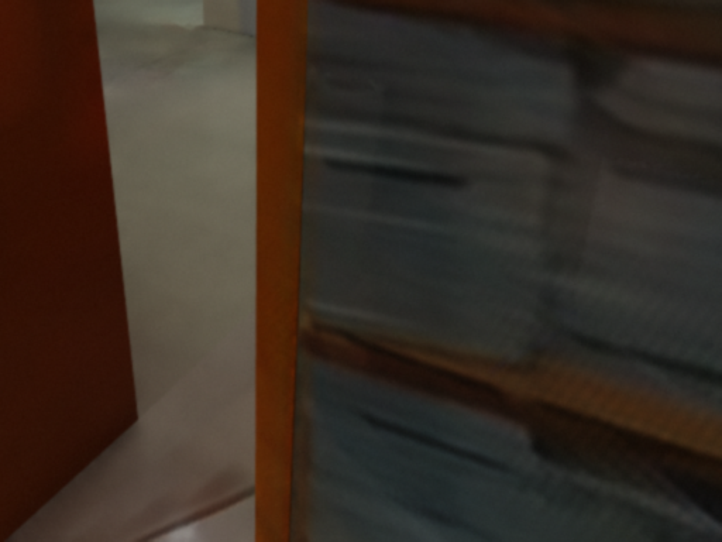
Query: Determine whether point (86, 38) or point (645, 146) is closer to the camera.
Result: point (645, 146)
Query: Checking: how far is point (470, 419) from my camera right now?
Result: about 20.6 inches
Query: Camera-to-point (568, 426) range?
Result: about 19.4 inches
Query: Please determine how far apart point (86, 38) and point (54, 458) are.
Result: about 23.1 inches
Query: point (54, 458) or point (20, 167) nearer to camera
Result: point (20, 167)
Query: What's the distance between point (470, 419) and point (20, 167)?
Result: about 25.0 inches
